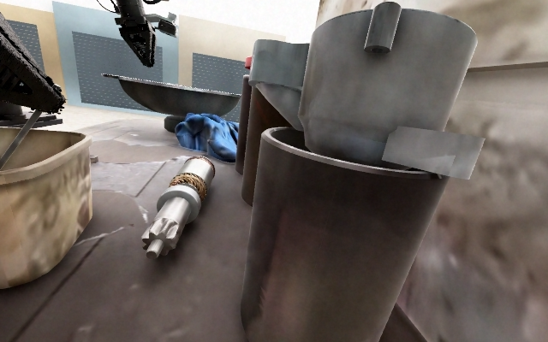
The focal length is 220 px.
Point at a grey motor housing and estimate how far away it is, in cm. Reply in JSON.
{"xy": [376, 96], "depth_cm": 8.6}
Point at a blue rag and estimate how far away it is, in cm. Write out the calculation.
Position in the image: (216, 131)
Endpoints: (202, 151), (215, 115)
Span in pixels = sqrt((215 - 202)^2 + (151 - 115)^2) = 38 px
Actual span ≈ 8.7 cm
Distance = focal length * actual span / span in pixels = 220 * 8.7 / 38 = 50.4 cm
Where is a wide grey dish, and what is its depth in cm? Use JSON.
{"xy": [176, 102], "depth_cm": 54.2}
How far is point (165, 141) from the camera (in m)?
0.535
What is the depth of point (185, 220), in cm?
20.1
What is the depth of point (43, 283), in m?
0.150
